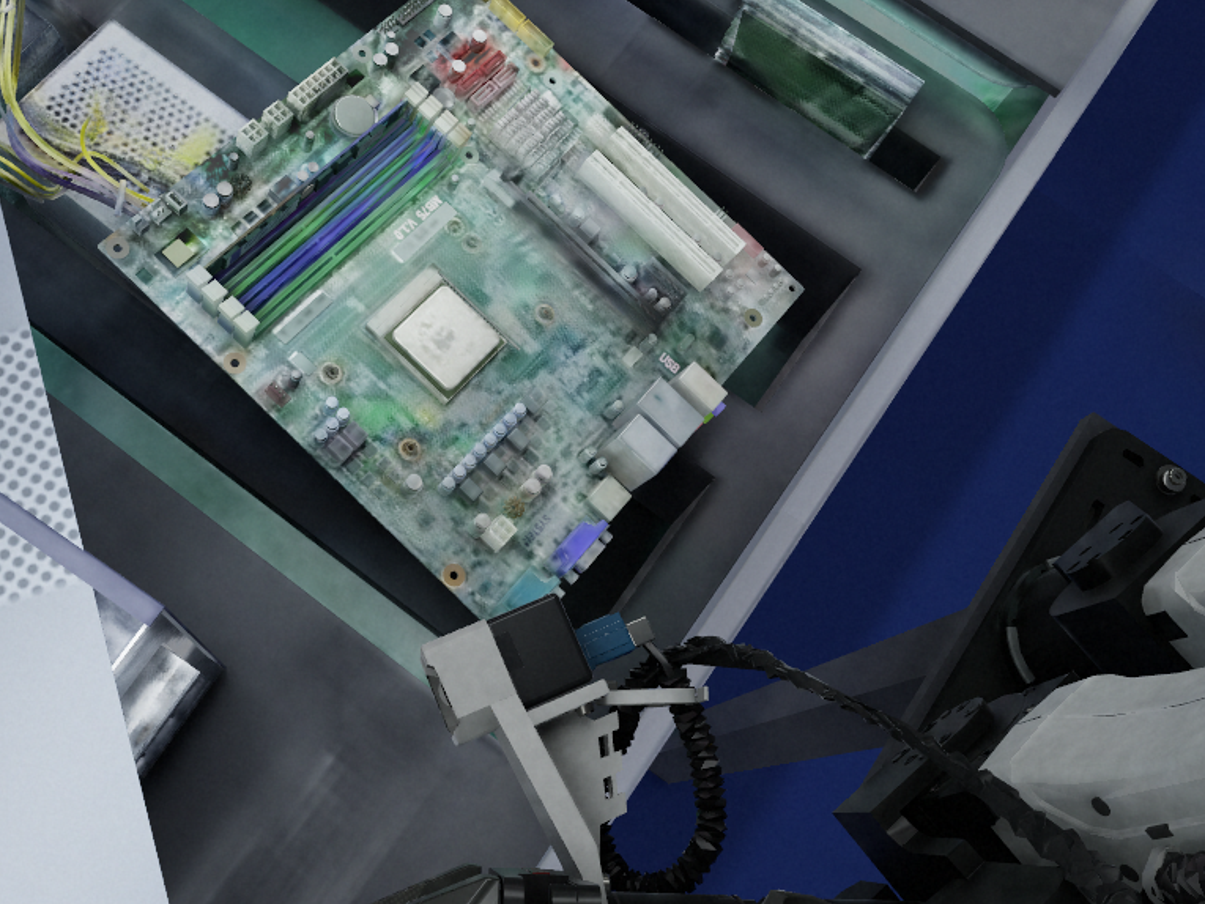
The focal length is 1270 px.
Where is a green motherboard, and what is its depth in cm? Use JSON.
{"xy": [548, 265], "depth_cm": 60.8}
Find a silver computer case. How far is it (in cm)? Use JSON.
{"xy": [156, 663], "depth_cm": 42.5}
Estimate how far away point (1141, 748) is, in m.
0.304
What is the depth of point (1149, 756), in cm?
29.8
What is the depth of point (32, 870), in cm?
36.9
